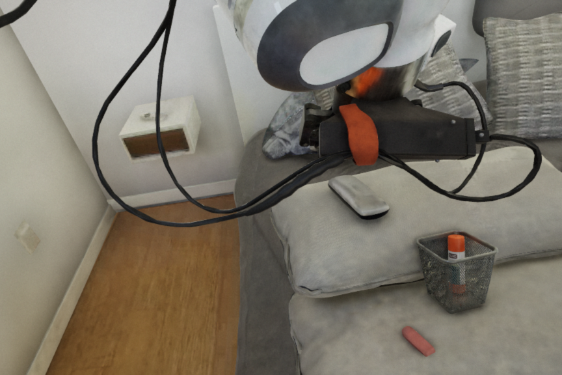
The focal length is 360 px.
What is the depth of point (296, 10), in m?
0.23
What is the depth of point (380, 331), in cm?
63.0
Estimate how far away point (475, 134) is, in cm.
33.2
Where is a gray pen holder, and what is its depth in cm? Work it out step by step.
Position in the image: (456, 305)
Endpoints: (453, 230), (471, 309)
Span in pixels = sqrt((471 - 453)^2 + (309 - 230)^2) = 81 px
Real span: about 13.9 cm
Depth = focal length * real span / span in pixels = 360 * 13.9 / 81 = 61.8 cm
